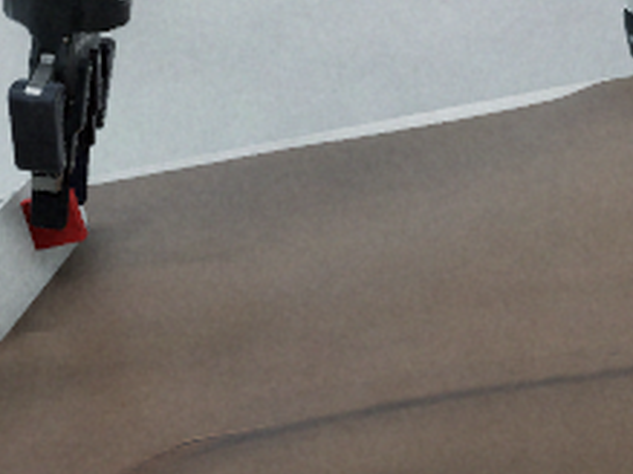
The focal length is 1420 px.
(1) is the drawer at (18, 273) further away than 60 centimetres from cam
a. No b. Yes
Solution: b. Yes
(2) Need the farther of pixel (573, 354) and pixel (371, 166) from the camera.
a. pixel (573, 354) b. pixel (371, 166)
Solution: b. pixel (371, 166)
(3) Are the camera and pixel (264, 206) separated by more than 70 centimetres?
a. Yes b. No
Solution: a. Yes
